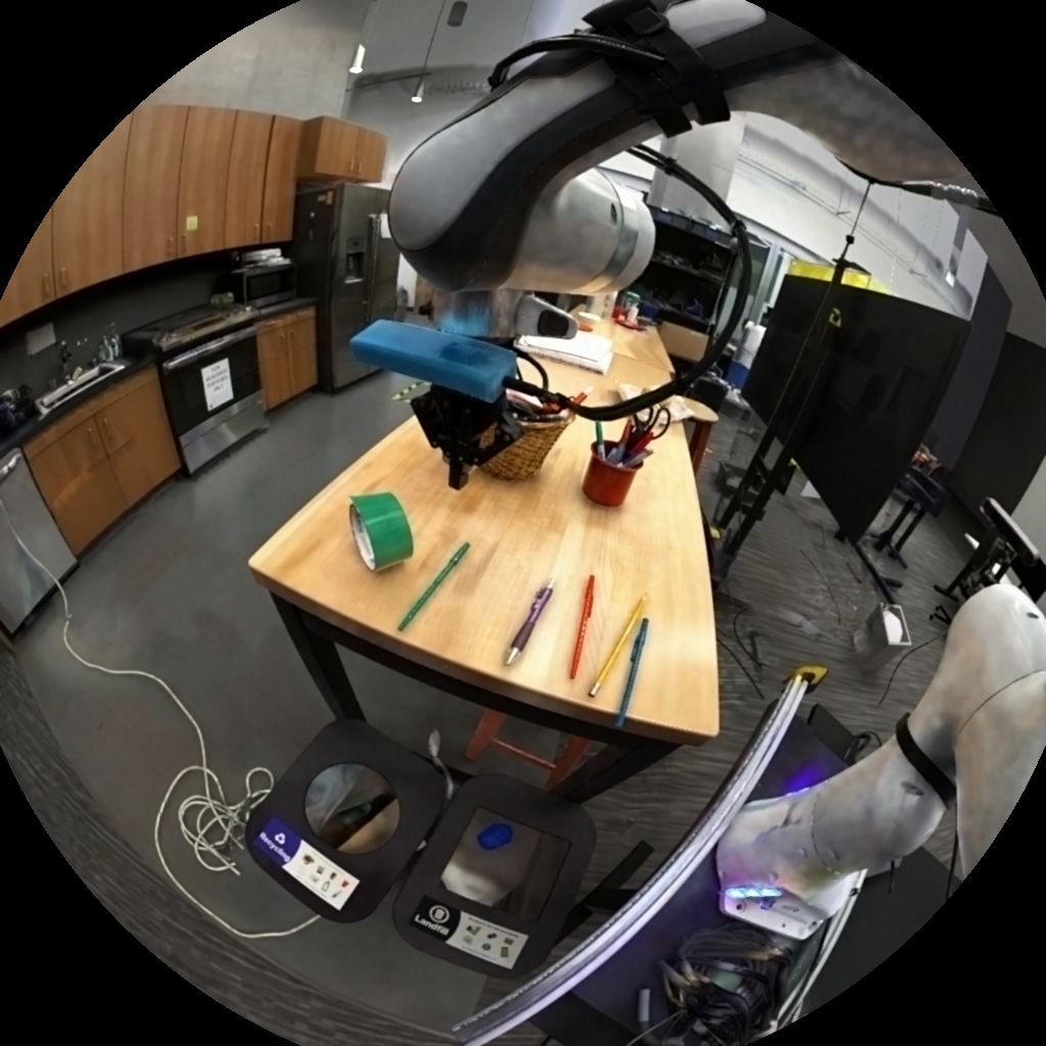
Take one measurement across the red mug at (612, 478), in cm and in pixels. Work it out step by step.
Physical size ≈ 8.0 cm
Edges: (586, 467), (631, 487)
Apparent size = √((631 − 586)² + (487 − 467)²) = 49 px
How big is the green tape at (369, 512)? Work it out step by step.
Physical size ≈ 8.4 cm
Edges: (369, 494), (392, 564)
Apparent size = √((392 − 369)² + (564 − 494)²) = 74 px
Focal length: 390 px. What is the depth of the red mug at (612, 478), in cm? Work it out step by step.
Depth = focal length × physical size / apparent size = 390 × 8.0 / 49 = 63.7 cm
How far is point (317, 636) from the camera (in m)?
0.53
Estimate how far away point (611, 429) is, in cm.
87.8
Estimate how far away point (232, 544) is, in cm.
159.8
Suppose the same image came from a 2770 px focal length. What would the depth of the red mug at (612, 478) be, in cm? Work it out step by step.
Depth = focal length × physical size / apparent size = 2770 × 8.0 / 49 = 452.2 cm
